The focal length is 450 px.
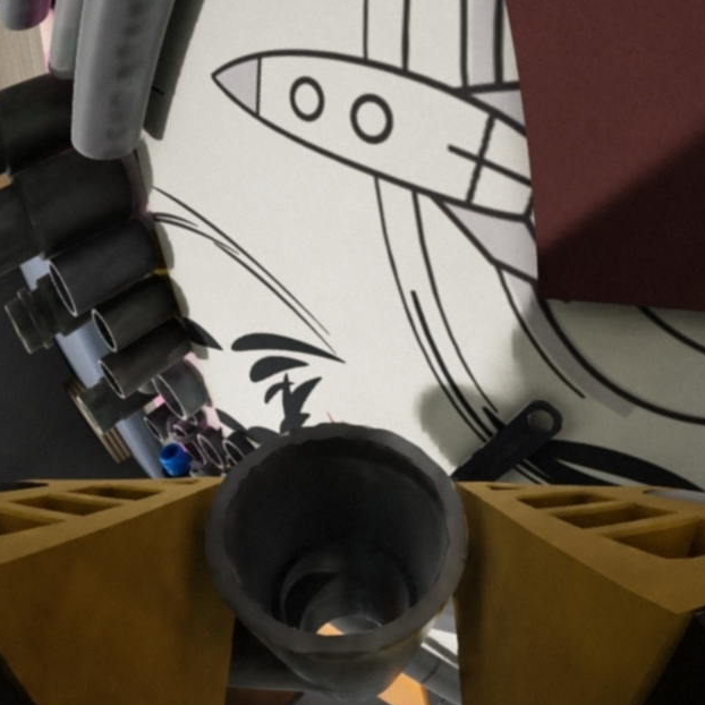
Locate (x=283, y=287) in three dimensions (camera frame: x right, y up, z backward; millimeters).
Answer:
(-20, 19, -129)

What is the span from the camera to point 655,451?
77 mm

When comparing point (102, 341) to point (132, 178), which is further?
point (102, 341)

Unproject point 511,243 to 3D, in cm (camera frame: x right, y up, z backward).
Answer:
(2.9, 2.0, -7.6)

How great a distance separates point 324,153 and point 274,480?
6.9 centimetres

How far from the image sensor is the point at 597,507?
0.132ft

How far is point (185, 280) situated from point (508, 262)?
13.4 centimetres

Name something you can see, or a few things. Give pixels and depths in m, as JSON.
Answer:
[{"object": "dark grey pipe fitting", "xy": [71, 207], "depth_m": 0.147}, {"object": "black strip", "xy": [507, 443], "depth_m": 0.101}, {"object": "dark grey pipe ring", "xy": [212, 438], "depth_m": 0.249}]

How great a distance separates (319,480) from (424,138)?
0.207ft

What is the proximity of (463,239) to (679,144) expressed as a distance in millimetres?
45

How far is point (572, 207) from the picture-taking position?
5.9cm

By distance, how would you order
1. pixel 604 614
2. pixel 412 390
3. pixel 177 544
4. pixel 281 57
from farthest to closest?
1. pixel 412 390
2. pixel 281 57
3. pixel 177 544
4. pixel 604 614

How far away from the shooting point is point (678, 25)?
3.5 centimetres

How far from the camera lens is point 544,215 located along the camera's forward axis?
6.2 cm

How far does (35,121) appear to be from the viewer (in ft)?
0.442

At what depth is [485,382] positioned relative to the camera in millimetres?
99

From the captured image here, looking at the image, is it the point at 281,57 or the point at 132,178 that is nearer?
the point at 281,57

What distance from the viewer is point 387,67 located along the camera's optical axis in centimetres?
7.1
